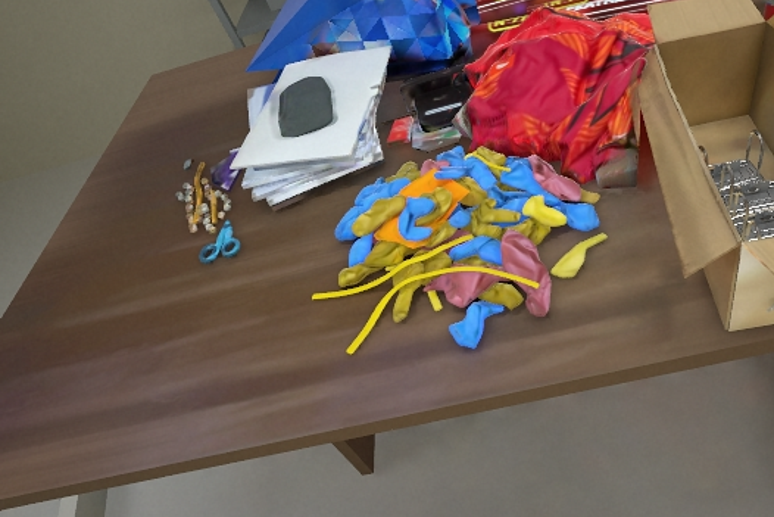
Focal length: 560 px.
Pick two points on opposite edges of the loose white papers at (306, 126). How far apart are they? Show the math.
Real size: about 29.2 cm
Edge pixels: (234, 159), (382, 93)
Size in the image = sqrt((382 - 234)^2 + (159 - 93)^2) = 162 px
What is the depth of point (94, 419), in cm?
73.9
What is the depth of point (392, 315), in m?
0.730
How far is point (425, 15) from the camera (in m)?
1.095
